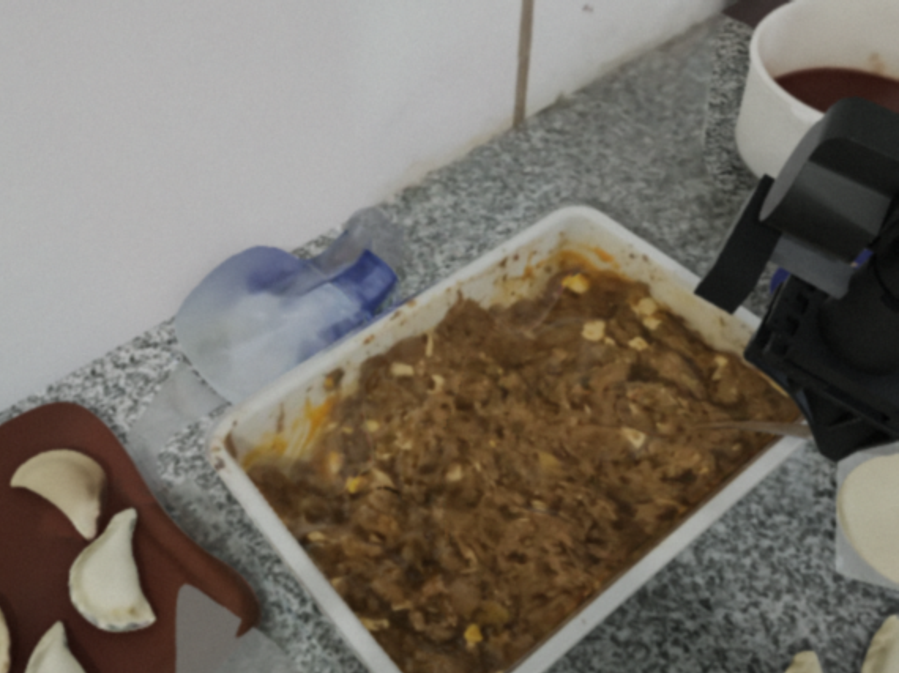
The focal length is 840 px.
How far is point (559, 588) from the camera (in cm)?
57.3
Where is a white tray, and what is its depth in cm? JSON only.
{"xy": [325, 409], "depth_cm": 68.8}
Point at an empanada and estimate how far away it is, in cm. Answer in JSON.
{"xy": [60, 468], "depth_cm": 68.4}
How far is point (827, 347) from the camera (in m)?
0.49
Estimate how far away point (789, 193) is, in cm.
42.1
